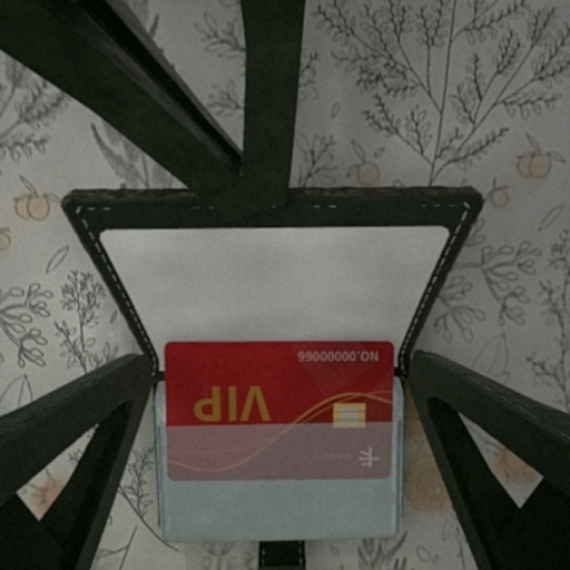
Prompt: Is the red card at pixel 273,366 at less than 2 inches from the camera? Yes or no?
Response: no

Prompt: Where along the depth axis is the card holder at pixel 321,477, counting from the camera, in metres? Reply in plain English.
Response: Along the camera's viewing axis, the card holder at pixel 321,477 is 0.110 metres out.

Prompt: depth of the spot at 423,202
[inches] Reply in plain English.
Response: The range from the camera to the spot at 423,202 is 2.8 inches.

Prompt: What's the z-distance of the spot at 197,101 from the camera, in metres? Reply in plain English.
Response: From where the picture was taken, the spot at 197,101 is about 0.064 metres away.

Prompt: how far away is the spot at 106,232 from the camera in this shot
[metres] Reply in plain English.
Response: From the lens, the spot at 106,232 is about 0.076 metres away.

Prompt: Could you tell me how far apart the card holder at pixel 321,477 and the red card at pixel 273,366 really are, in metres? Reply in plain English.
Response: The distance from the card holder at pixel 321,477 to the red card at pixel 273,366 is 0.047 metres.

